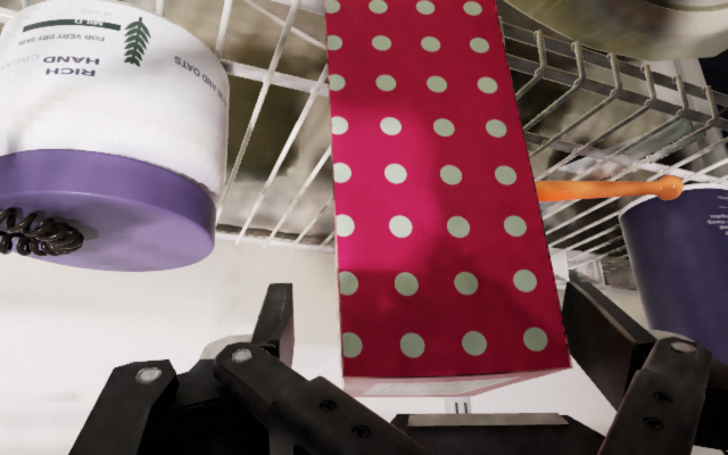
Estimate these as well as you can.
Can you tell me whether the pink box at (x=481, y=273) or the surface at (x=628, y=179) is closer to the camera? The pink box at (x=481, y=273)
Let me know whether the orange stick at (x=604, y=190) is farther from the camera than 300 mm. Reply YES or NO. YES
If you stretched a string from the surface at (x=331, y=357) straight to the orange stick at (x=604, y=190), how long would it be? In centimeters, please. 28.6 cm
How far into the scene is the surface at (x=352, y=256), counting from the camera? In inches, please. 6.2 in
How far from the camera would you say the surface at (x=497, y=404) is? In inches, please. 21.4 in
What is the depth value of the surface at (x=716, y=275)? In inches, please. 13.4 in
